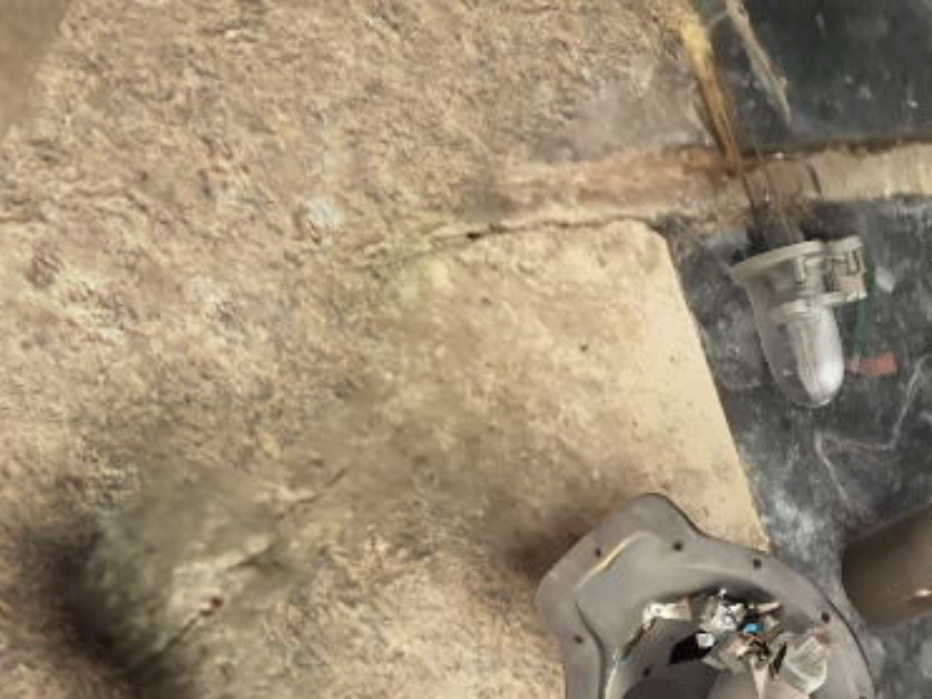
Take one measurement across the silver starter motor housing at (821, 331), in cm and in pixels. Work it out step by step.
Real size: about 16.5 cm
Edge pixels: (792, 244), (839, 386)
Apparent size = sqrt((839 - 792)^2 + (386 - 244)^2) = 150 px
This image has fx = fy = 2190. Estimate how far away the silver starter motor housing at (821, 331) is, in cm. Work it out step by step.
Distance = focal length * real size / apparent size = 2190 * 16.5 / 150 = 240.9 cm
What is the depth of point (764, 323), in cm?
239.4
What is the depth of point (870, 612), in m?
2.389
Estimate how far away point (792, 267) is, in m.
2.383
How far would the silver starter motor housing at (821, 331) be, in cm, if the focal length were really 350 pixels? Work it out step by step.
Distance = focal length * real size / apparent size = 350 * 16.5 / 150 = 38.5 cm
